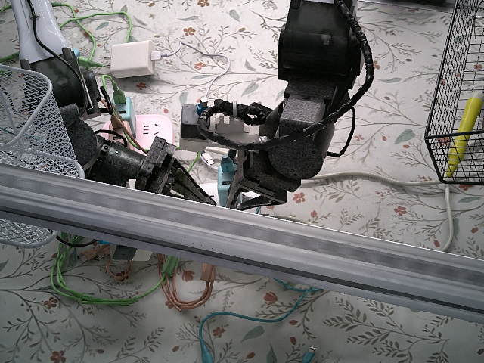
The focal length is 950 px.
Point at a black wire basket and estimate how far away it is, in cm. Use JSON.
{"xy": [448, 37], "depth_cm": 91.4}
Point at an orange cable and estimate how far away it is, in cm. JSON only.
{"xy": [207, 274], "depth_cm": 110.5}
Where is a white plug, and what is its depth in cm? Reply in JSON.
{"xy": [123, 66], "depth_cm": 134.1}
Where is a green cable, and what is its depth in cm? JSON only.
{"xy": [168, 268], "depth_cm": 115.1}
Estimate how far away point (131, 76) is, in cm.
136.9
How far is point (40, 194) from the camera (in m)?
0.655
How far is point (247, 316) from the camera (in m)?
1.091
